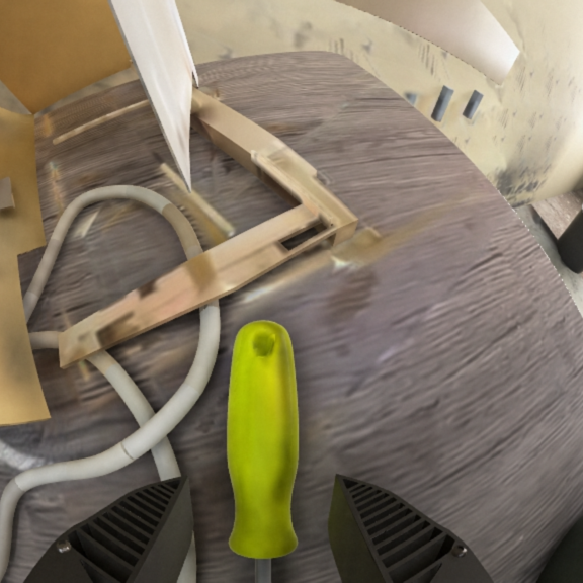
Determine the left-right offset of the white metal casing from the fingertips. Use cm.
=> 5.2 cm to the left
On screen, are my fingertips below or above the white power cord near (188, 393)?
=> below
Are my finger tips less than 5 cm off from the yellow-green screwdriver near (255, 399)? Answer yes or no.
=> yes
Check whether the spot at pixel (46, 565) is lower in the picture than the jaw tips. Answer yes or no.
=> yes
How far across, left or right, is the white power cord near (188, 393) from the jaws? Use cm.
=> 2.8 cm to the left
